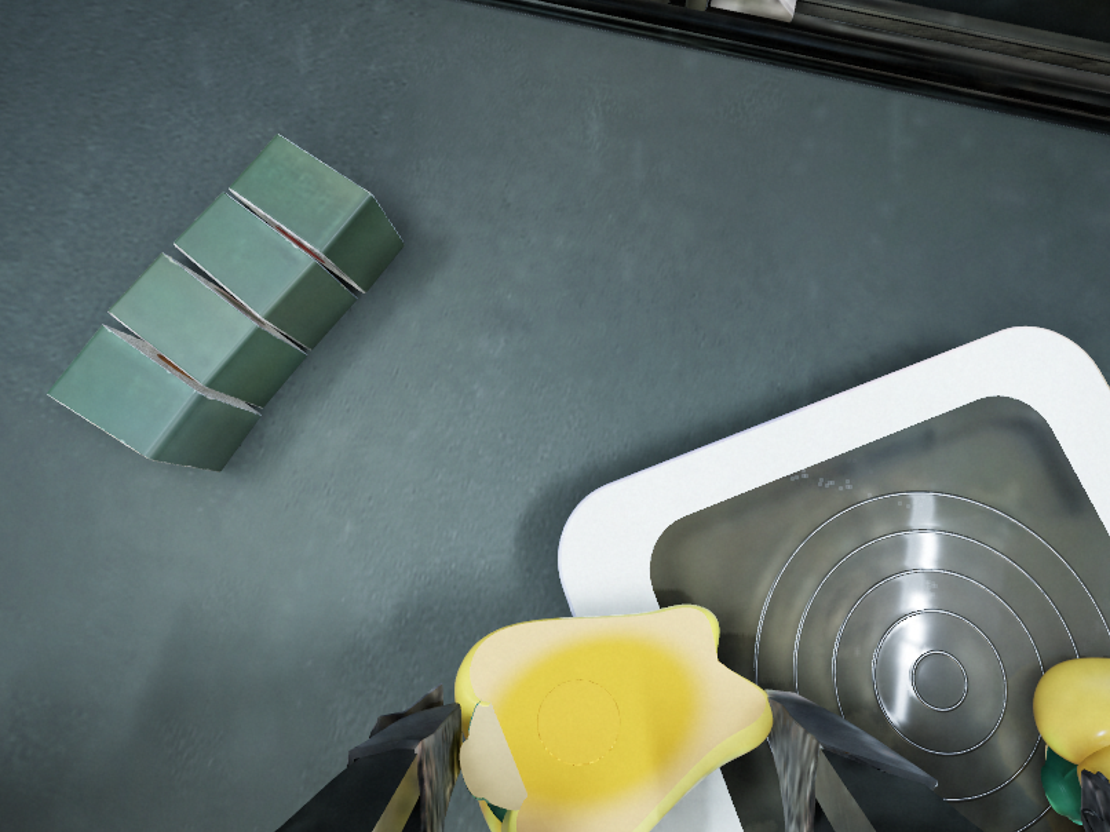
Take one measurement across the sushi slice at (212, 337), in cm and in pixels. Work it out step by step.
Actual span ≈ 5.0 cm
Endpoints: (136, 279), (279, 388)
Apparent span = √((279 - 136)² + (388 - 279)²) = 180 px
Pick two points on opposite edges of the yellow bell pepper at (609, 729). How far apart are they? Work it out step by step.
Actual span ≈ 5.9 cm
Endpoints: (461, 745), (771, 713)
Apparent span = √((771 - 461)² + (745 - 713)²) = 312 px
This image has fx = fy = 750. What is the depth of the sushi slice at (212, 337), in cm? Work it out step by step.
Distance from the camera = focal length · actual span / apparent span = 750 · 5.0 / 180 = 20.8 cm
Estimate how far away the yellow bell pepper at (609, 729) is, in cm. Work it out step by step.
Distance from the camera = focal length · actual span / apparent span = 750 · 5.9 / 312 = 14.2 cm
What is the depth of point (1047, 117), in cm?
26.0
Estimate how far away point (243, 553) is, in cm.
22.2
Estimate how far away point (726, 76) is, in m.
0.266
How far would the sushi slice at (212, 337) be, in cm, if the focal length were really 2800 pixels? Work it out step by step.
Distance from the camera = focal length · actual span / apparent span = 2800 · 5.0 / 180 = 77.8 cm
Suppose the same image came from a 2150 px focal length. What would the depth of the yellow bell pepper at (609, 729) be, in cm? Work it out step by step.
Distance from the camera = focal length · actual span / apparent span = 2150 · 5.9 / 312 = 40.7 cm
